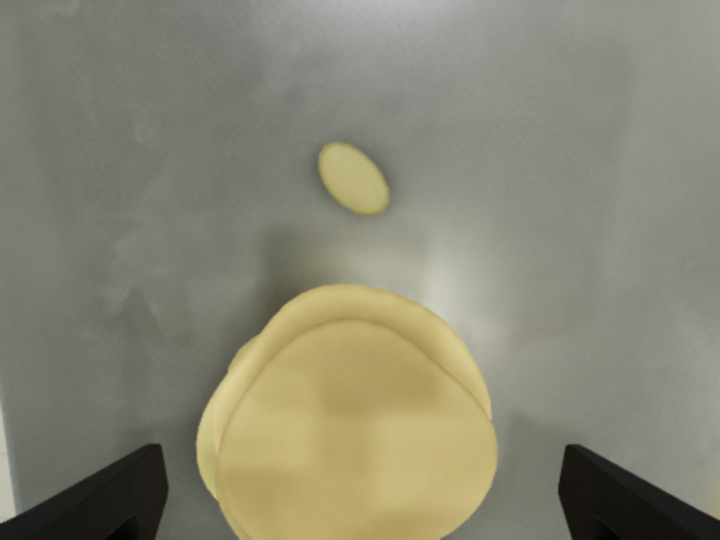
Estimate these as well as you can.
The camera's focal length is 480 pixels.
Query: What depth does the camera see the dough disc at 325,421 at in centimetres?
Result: 11.4 centimeters.
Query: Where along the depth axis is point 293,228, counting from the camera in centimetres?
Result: 12.6 centimeters.
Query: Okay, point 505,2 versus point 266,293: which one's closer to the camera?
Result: Point 505,2.
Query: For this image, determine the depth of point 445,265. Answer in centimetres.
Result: 12.9 centimeters.
